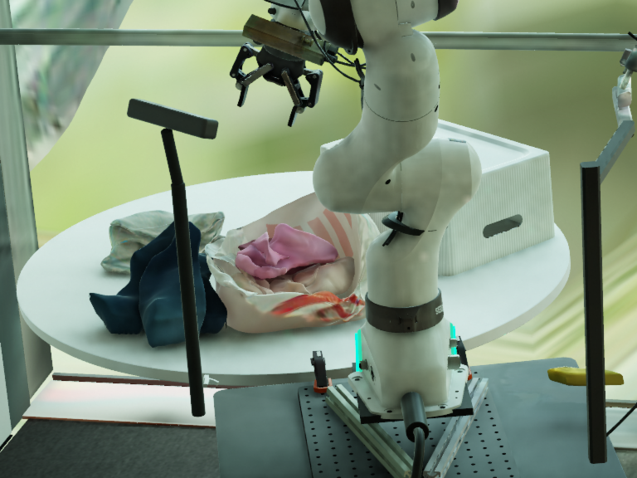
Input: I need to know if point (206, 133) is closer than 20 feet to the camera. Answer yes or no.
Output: Yes.
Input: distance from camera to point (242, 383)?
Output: 13.1 feet.
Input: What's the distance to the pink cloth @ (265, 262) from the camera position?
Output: 13.7 feet.
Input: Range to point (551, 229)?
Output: 14.6 feet.
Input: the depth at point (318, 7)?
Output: 11.0 feet.
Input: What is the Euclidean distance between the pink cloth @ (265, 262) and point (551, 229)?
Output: 2.0 feet.
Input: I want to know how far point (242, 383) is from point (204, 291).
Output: 0.7 feet.
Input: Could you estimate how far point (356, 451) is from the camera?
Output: 12.0 feet.
